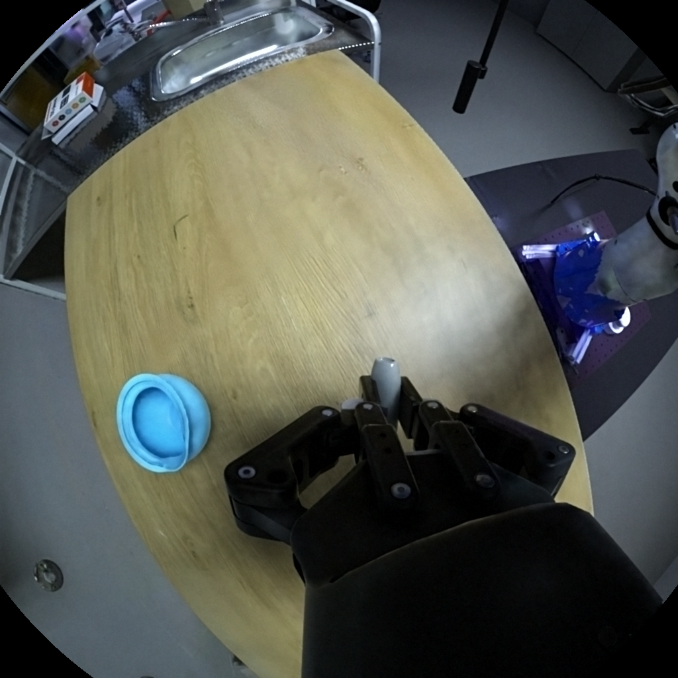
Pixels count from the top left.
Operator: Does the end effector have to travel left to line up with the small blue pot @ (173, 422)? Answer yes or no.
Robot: Yes
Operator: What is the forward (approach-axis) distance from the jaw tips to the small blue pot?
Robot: Approx. 0.121 m
